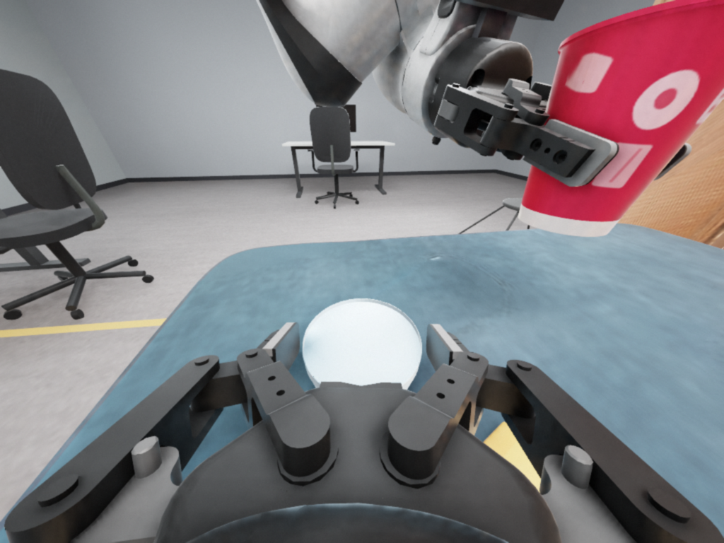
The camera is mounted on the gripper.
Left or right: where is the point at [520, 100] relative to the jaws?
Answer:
Right.
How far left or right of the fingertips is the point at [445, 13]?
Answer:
Right 68 mm.
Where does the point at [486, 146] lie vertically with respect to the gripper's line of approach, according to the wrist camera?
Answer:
Up 122 mm.
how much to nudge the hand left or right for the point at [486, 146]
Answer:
Right 77 mm.
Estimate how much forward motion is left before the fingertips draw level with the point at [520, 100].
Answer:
12 mm.
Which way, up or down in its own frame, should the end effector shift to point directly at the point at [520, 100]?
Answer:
Up.
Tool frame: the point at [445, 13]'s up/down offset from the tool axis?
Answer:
Up 252 mm.
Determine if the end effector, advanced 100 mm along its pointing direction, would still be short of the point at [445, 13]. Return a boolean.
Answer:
False
